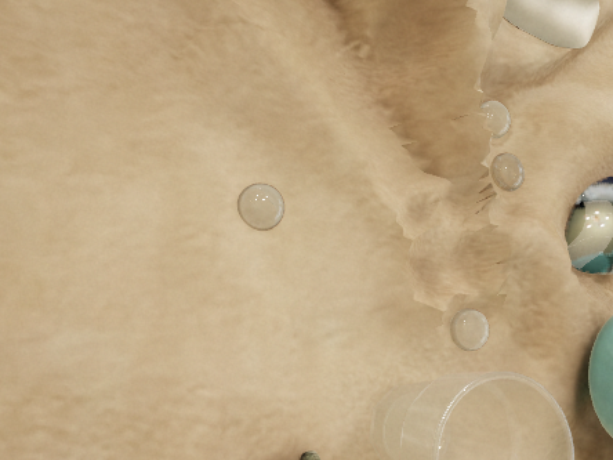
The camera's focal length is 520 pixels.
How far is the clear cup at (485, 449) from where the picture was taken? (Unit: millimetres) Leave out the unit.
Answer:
186
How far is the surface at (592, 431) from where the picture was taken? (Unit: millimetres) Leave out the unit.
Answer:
226
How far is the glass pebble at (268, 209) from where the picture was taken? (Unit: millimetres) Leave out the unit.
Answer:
193
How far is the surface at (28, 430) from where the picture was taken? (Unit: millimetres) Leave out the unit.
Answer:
164
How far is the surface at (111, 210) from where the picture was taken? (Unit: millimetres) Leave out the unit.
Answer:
184
